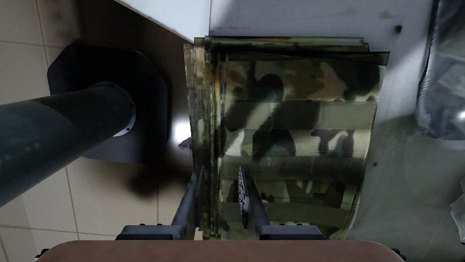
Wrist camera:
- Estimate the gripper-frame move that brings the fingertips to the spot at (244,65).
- Right: 0.018 metres, then up: 0.088 metres, then forward: 0.024 metres.
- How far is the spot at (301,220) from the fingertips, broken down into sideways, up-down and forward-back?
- Right: 0.084 metres, then down: 0.064 metres, then forward: 0.028 metres.
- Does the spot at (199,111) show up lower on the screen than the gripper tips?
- No.
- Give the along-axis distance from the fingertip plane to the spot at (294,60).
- 0.024 metres.
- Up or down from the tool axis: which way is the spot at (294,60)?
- Up.
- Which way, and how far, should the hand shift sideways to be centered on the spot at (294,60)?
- Right: 0.057 metres.
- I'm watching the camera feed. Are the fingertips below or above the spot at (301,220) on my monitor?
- Above.
